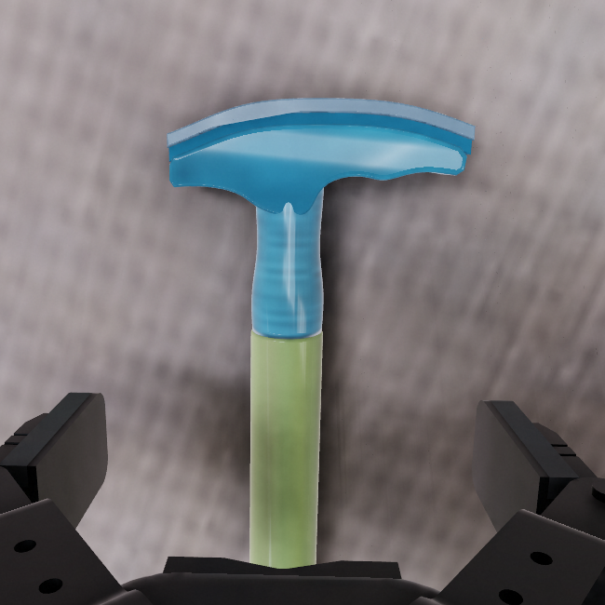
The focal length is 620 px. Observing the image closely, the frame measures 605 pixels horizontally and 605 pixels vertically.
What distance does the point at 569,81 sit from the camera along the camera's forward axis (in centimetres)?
16.1

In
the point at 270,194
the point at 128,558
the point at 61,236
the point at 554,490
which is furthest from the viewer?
the point at 128,558

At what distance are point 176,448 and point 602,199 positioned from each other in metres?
0.14

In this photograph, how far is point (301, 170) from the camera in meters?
0.14

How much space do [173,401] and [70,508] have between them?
0.205ft

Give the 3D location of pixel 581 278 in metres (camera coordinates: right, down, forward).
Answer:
(0.077, -0.007, 0.173)

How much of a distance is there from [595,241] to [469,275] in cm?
3.5

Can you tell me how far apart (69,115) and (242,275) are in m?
0.06

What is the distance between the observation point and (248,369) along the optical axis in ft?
0.59

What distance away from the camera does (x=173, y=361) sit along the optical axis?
0.18 meters

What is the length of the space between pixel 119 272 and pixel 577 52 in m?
0.14

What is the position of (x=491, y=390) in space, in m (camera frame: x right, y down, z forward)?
(0.055, 0.025, 0.181)

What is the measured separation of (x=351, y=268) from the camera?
173 mm

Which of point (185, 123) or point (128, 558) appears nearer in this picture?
point (185, 123)

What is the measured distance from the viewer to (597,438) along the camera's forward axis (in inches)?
7.27

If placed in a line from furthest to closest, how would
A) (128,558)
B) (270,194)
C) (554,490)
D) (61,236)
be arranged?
(128,558)
(61,236)
(270,194)
(554,490)

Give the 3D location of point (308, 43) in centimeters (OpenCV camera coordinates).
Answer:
(0.2, -6.7, 15.9)

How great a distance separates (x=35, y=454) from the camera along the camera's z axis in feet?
0.36

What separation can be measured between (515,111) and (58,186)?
124 millimetres

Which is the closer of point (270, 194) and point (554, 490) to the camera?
point (554, 490)

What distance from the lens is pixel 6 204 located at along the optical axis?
0.555ft

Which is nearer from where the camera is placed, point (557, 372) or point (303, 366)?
point (303, 366)

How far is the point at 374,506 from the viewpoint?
0.19m
